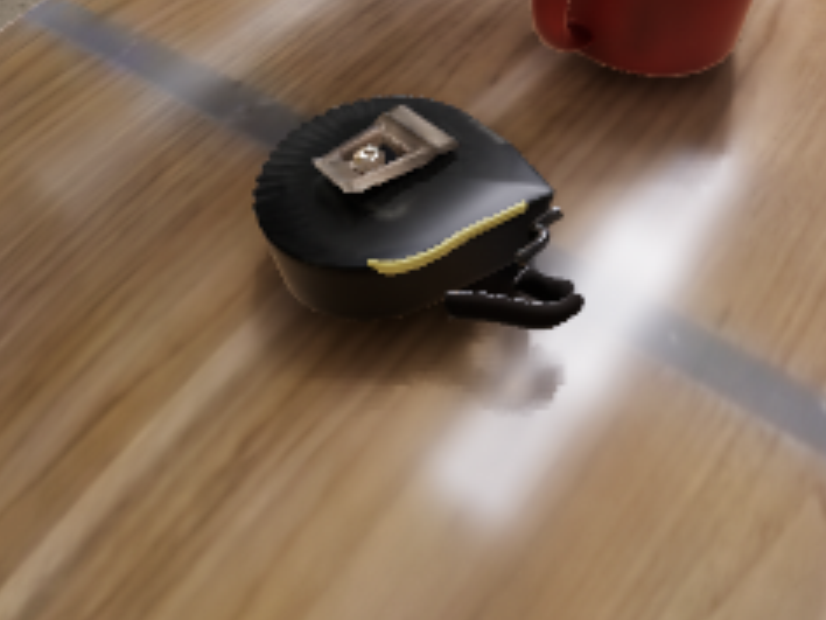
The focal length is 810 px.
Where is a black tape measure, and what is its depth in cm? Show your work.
Position in the image: (344, 211)
Edges: (255, 203), (562, 215)
Apparent size = √((562 − 255)² + (215 − 203)²) = 307 px
True size ≈ 8.3 cm
Depth = focal length × true size ÷ apparent size = 810 × 8.3 ÷ 307 = 21.9 cm
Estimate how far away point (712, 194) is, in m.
0.26
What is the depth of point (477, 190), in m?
0.21
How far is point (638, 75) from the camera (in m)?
0.29
